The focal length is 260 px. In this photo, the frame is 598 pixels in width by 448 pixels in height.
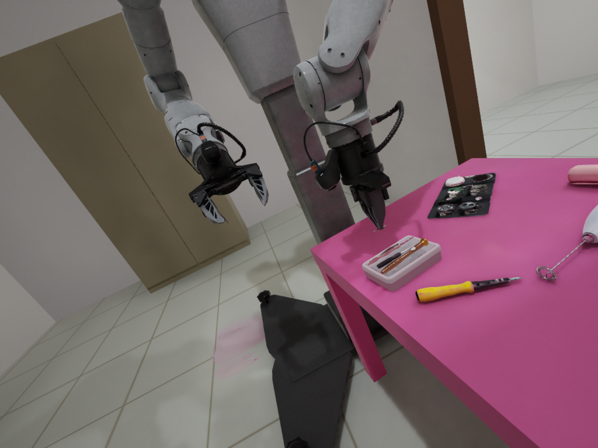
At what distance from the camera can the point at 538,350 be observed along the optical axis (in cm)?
26.2

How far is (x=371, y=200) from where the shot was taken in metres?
0.44

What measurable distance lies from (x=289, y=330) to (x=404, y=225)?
0.66m

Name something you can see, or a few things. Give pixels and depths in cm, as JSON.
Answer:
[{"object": "black bit wallet", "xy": [475, 192], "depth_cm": 57.1}, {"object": "yellow screwdriver", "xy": [450, 290], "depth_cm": 35.5}, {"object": "plastic box", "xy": [417, 268], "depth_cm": 41.5}, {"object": "white handheld frother", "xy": [591, 224], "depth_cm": 34.3}, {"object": "pink handheld fan", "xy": [580, 177], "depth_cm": 45.1}]

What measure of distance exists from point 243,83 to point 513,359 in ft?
2.38

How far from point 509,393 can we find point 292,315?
919 millimetres

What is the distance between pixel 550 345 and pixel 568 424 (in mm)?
75

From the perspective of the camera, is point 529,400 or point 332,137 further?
point 332,137

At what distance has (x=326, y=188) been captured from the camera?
17.06 inches

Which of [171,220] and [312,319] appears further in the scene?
[171,220]

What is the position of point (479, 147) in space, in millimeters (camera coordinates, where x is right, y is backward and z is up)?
(726, -1056, 307)

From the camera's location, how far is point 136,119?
1.79 m

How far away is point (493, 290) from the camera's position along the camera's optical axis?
0.34 m

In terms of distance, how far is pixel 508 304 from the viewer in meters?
0.32

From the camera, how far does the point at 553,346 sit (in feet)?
0.85

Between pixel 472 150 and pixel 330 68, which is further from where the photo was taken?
pixel 472 150

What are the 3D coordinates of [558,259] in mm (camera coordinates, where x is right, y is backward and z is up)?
(343, -346, -47)

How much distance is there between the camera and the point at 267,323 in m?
1.12
